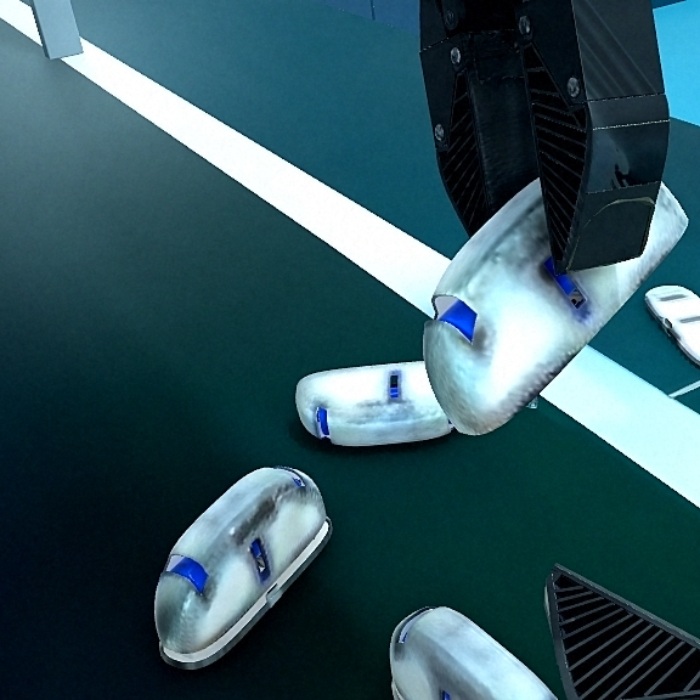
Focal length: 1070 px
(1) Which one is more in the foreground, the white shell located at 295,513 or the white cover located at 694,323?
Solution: the white shell
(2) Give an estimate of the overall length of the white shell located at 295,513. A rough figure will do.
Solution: 0.09 m
